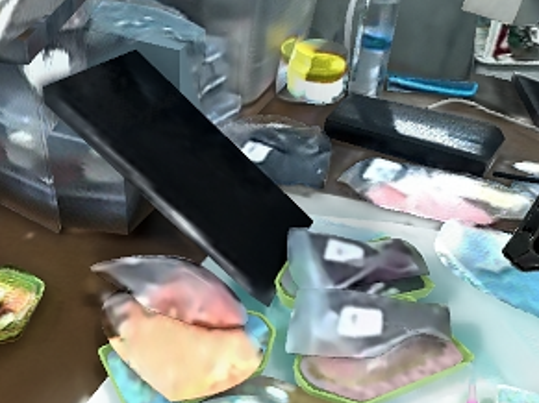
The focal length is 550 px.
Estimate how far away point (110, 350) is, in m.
0.25
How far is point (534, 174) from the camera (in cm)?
38.7
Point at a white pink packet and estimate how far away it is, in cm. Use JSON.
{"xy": [454, 202], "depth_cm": 34.9}
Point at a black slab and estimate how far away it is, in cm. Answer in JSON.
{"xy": [137, 126], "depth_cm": 30.3}
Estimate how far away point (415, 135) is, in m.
0.40
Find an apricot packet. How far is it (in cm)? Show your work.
Position in the image: (147, 348)
Endpoints: (105, 333), (249, 375)
Size in pixels = √((249 - 105)² + (375 - 333)²) = 150 px
Physical size ≈ 6.8 cm
Distance = focal length · physical size / size in pixels = 550 · 6.8 / 150 = 24.9 cm
